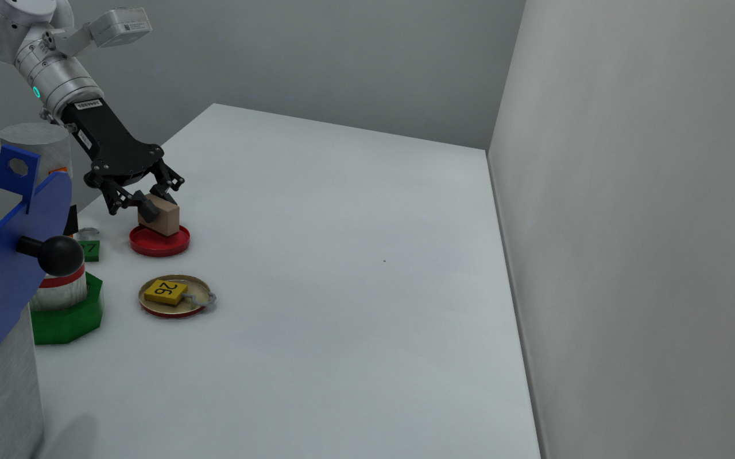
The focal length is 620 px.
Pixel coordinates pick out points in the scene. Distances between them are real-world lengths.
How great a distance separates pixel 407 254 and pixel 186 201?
0.28m

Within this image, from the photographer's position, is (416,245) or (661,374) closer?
(661,374)

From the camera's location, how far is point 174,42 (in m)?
1.10

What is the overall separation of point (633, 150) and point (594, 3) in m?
0.23

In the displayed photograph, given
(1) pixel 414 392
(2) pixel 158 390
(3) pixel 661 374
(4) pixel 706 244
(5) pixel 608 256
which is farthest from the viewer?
(1) pixel 414 392

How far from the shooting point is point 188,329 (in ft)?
1.83

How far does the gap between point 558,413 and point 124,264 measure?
1.443 feet

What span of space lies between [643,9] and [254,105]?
79.5 cm

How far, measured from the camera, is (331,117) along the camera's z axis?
112.8 centimetres

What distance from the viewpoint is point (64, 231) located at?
0.48m

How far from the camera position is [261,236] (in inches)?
28.59

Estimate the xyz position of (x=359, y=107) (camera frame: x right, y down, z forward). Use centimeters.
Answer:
(-1.5, -22.0, 111.4)

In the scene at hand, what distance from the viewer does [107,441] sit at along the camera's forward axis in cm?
43.8

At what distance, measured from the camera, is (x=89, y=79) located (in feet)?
2.18

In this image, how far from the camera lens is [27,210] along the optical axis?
1.024 feet

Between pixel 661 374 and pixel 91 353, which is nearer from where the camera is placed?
pixel 661 374

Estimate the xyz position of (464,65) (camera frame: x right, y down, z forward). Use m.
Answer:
(0.167, -0.282, 1.061)
